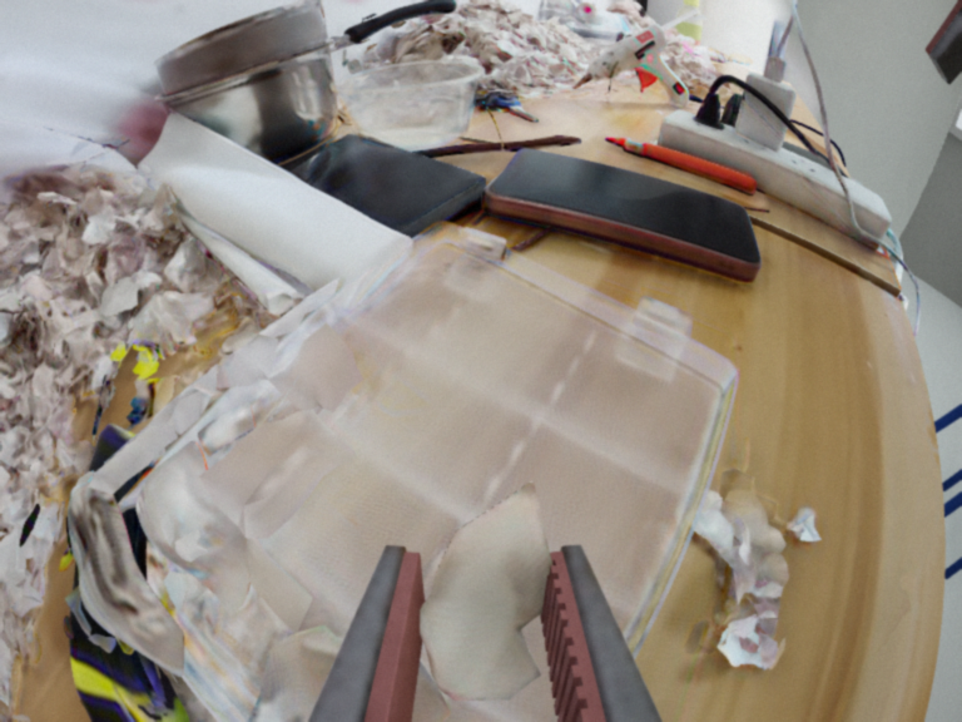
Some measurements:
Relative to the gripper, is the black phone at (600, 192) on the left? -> No
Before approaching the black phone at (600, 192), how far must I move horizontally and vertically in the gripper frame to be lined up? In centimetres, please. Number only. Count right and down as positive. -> [6.8, -10.8]
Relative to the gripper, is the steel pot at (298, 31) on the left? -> Yes
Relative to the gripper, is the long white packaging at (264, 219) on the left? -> Yes
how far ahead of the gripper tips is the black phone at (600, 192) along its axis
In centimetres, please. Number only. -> 17.5
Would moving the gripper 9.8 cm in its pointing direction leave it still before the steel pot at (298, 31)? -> Yes
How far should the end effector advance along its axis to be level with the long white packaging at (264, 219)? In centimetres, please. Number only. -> 13.4
